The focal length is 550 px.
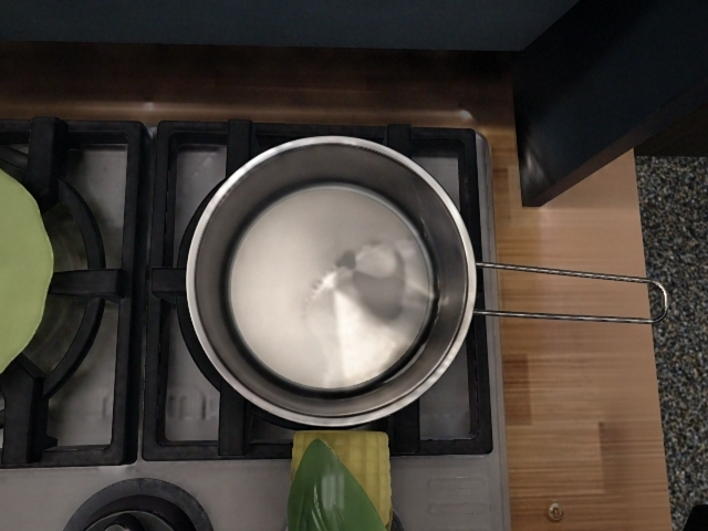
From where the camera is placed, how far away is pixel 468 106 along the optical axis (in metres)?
0.261

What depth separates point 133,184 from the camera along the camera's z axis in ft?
0.724

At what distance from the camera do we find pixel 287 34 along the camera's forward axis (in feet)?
0.645

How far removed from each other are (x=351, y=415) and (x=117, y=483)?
0.104 metres

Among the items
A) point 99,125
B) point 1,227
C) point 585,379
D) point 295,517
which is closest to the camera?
point 295,517

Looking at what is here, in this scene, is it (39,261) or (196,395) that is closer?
(39,261)

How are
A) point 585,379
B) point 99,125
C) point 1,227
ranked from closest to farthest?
point 1,227 → point 99,125 → point 585,379

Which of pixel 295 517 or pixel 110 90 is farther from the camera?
pixel 110 90

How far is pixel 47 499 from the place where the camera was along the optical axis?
21.0 cm

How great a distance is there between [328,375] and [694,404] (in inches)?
30.70

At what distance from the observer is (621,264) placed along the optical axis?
25.4 centimetres

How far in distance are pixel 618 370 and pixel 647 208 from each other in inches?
26.71

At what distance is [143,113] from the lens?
24.9 cm

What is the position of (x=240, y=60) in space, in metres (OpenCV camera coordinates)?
(-0.053, -0.096, 0.256)

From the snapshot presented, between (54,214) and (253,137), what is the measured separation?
0.089m

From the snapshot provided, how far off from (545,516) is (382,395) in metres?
0.105

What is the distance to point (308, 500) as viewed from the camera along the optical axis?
17.4 cm

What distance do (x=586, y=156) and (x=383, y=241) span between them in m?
0.079

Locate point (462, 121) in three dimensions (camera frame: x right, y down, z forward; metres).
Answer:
(0.051, -0.068, 0.260)

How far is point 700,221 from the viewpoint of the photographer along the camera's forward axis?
32.67 inches

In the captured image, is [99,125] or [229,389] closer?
[229,389]

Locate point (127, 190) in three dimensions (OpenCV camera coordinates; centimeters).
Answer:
(-9.1, -3.0, 22.0)

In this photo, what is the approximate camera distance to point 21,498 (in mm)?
210
